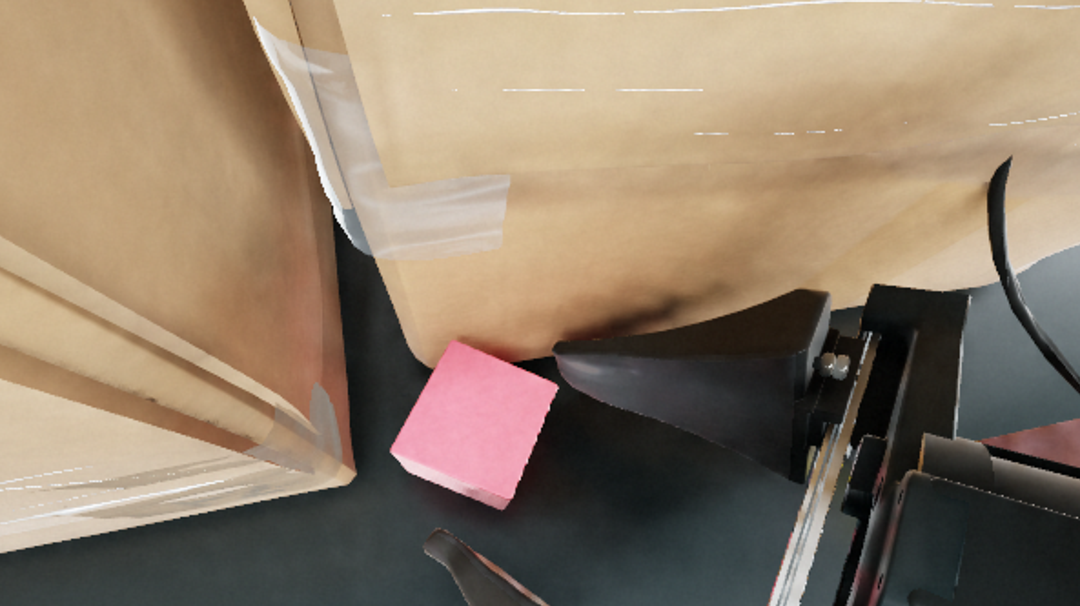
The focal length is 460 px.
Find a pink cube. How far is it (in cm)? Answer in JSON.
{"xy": [458, 432], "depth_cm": 12.5}
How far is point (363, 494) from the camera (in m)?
0.150
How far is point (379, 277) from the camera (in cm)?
17.9
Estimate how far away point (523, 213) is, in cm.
8.9
